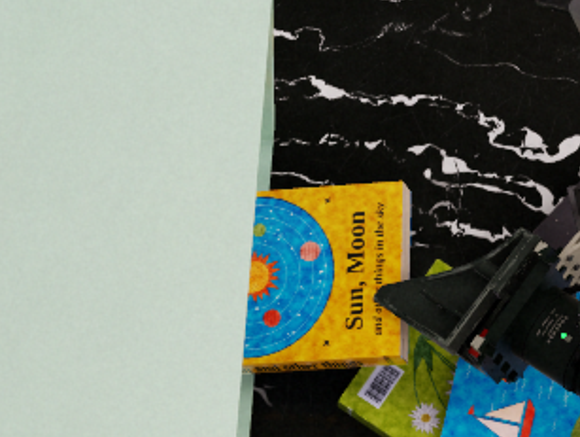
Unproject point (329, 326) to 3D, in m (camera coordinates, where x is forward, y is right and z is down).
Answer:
(2.699, 0.028, 0.076)

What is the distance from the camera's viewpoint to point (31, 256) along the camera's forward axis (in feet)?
8.070

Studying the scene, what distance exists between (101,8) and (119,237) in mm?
156

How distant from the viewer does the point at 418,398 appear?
2.774 meters

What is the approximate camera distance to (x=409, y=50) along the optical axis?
286.4 centimetres

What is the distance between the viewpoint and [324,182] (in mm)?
2838

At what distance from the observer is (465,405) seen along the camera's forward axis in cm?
274.6

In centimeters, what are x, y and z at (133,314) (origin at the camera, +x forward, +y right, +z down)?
(245.0, -10.1, 6.2)

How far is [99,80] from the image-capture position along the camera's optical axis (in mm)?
2490

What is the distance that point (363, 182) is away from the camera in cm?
283.8

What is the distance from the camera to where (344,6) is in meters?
2.873

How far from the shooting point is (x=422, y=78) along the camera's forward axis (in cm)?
285.9

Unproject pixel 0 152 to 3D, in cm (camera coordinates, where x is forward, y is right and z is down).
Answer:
(247.7, -18.8, -4.3)
